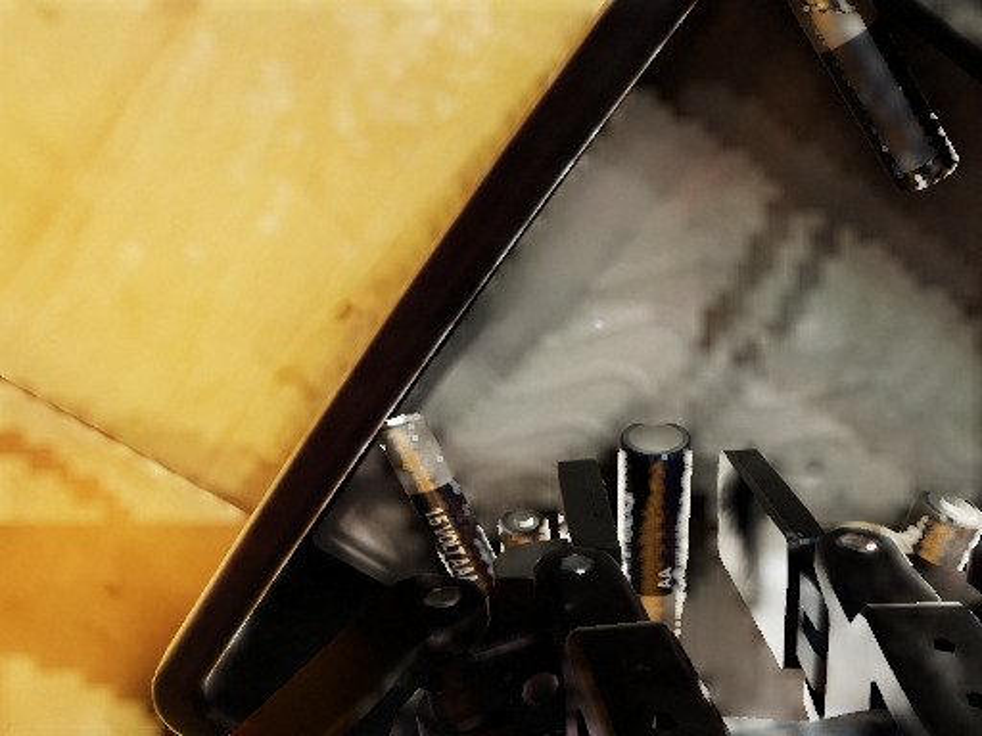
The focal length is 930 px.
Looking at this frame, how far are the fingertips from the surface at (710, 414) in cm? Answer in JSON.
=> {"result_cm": 2.0}
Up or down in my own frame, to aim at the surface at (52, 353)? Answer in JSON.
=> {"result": "up"}
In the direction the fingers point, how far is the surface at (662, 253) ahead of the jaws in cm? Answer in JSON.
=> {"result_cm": 0.5}
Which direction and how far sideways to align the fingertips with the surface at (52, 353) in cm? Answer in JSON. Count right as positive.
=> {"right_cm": -11.7}
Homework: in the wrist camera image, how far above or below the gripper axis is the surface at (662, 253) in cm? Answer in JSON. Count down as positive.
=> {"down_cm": -4.6}
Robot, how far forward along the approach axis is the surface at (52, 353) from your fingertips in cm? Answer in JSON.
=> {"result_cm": 2.2}
